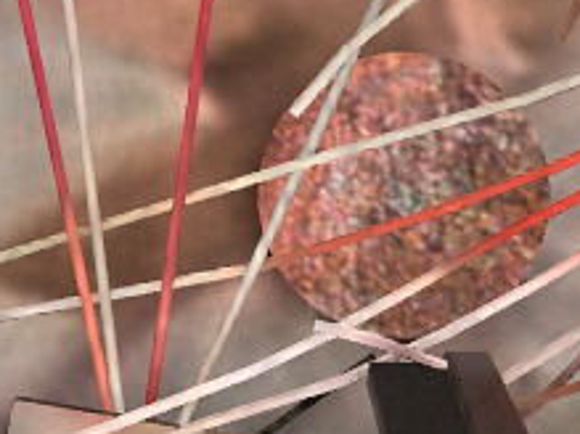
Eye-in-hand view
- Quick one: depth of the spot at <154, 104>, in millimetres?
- Depth: 162 millimetres.
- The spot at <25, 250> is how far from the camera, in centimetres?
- Roughly 14.9 centimetres from the viewpoint.
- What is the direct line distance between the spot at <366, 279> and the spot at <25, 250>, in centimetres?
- Best guess: 3.8 centimetres.
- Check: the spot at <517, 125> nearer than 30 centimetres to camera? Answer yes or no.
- Yes
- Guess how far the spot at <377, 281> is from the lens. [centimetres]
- I'd say 15.7 centimetres.
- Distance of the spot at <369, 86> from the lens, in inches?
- Approximately 6.1 inches.
